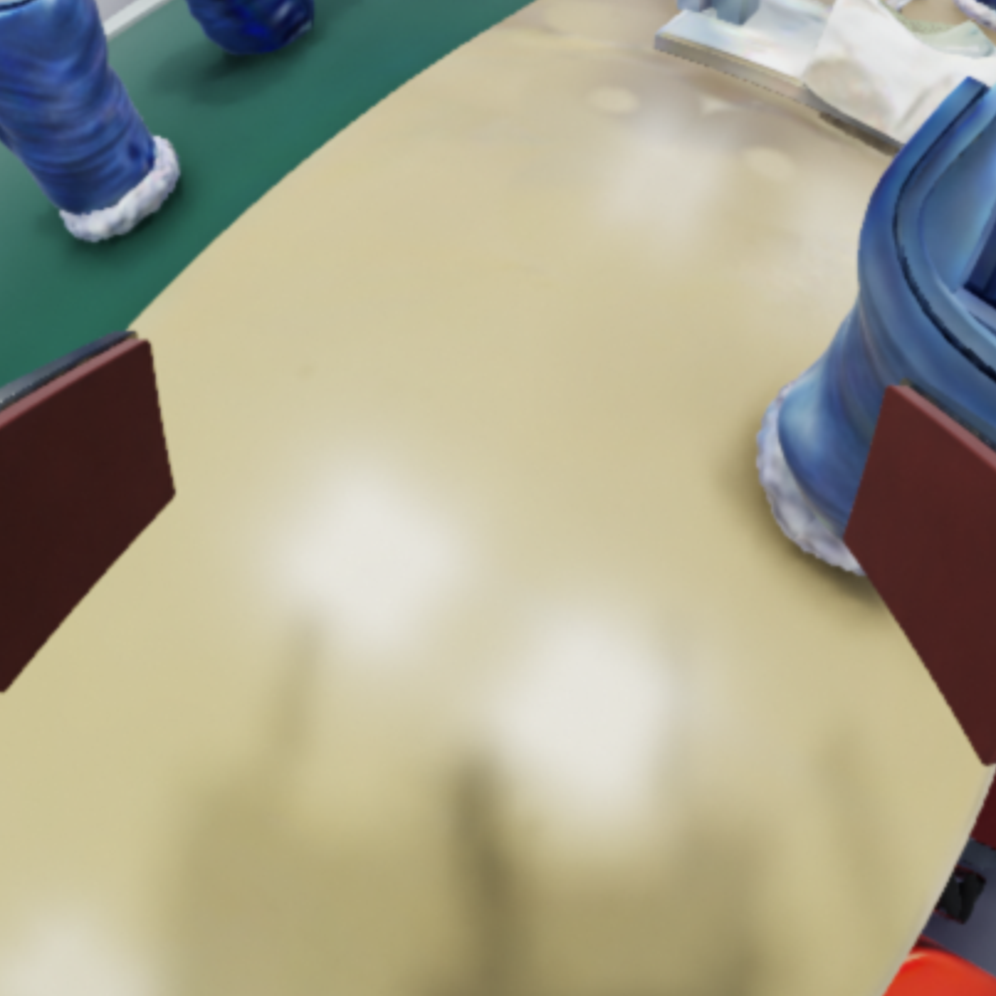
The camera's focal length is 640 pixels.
Can you confirm the surface at (77,720) lies to the right of the end effector? Answer yes or no.
No
Can you confirm the surface at (955,231) lies to the right of the end effector? Answer yes or no.
Yes
Can you confirm the surface at (38,819) lies to the right of the end effector? Answer yes or no.
No
What forward advance puts the fingertips level with the surface at (38,819)?
0.2 inches
